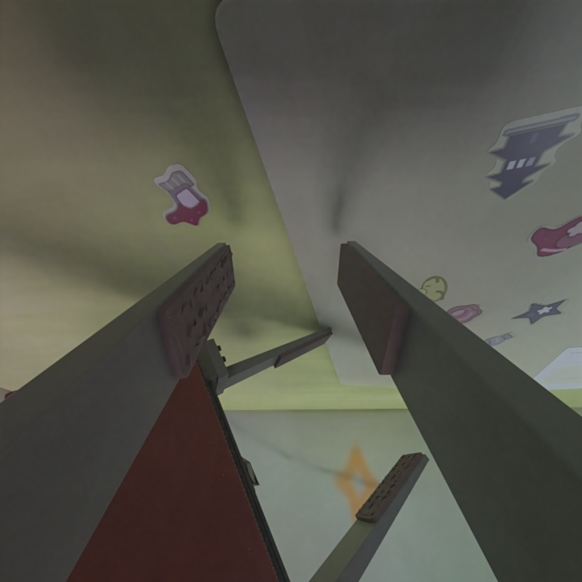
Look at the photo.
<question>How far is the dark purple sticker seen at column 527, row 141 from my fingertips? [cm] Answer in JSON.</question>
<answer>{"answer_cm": 10.3}</answer>
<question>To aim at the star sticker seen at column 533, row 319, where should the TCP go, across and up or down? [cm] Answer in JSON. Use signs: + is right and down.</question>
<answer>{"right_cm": 17.0, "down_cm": 5.2}</answer>
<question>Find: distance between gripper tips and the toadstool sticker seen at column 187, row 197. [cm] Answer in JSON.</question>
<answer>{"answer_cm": 6.6}</answer>
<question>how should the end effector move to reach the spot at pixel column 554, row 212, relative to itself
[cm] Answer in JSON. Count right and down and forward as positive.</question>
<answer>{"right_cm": 12.3, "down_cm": -2.0, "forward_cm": 1.3}</answer>
